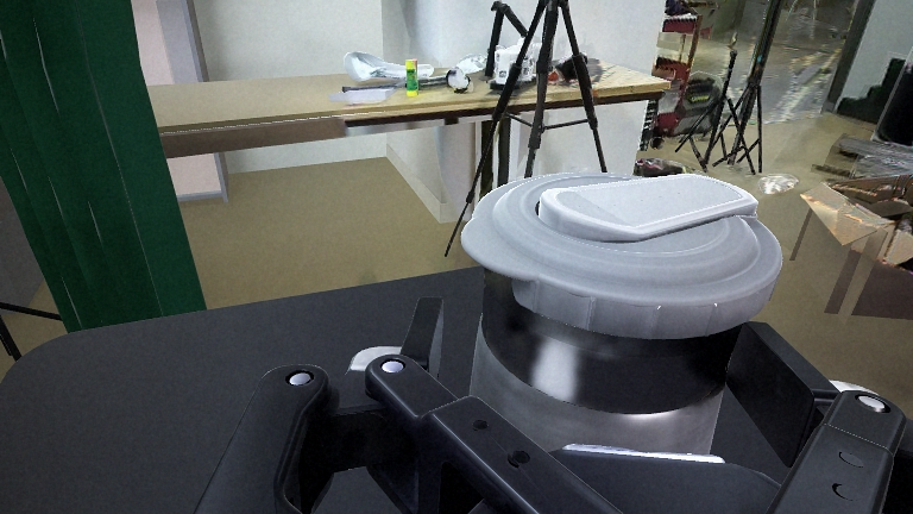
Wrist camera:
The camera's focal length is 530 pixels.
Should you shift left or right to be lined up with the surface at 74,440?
left

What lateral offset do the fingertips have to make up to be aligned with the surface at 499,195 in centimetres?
left 2.6 cm

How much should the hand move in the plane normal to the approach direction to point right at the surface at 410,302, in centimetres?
left 11.2 cm and down 16.3 cm

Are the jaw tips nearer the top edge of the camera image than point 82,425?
yes

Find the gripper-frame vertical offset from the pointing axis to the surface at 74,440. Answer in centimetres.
down 19.0 cm

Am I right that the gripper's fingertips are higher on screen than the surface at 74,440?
yes

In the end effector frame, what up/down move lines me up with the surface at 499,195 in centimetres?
up 3.7 cm

